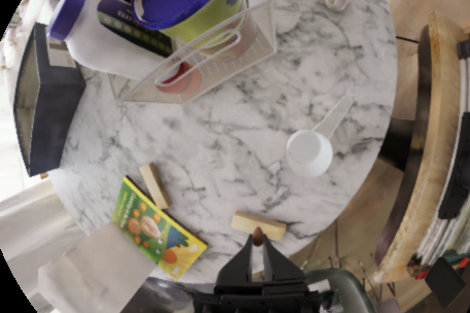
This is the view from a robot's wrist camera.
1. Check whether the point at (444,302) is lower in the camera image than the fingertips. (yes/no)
Yes.
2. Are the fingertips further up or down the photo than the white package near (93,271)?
In the photo, the fingertips appear further up.
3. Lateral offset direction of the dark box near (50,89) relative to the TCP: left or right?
My answer: left.
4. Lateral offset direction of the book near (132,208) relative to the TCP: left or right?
My answer: left.
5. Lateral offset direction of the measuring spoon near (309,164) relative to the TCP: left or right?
My answer: right.
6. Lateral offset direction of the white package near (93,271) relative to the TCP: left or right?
My answer: left.
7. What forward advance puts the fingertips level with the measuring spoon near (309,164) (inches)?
About 1.9 in, forward only.
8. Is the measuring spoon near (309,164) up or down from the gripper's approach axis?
It's up in the gripper's frame.
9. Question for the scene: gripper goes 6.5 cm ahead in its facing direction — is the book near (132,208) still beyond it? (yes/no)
Yes
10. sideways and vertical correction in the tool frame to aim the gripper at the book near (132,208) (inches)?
Move the gripper 9.1 in left and 0.7 in down.
